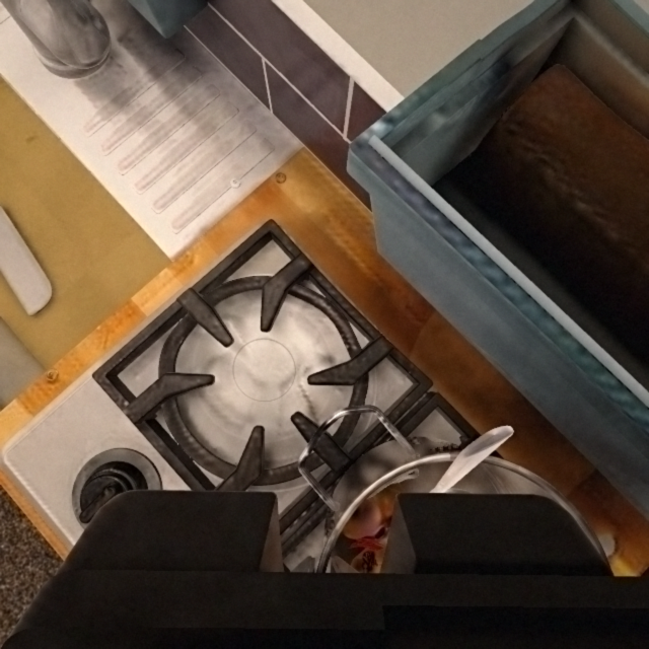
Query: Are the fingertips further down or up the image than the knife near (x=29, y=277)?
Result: down
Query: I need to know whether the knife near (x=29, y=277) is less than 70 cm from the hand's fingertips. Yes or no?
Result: yes
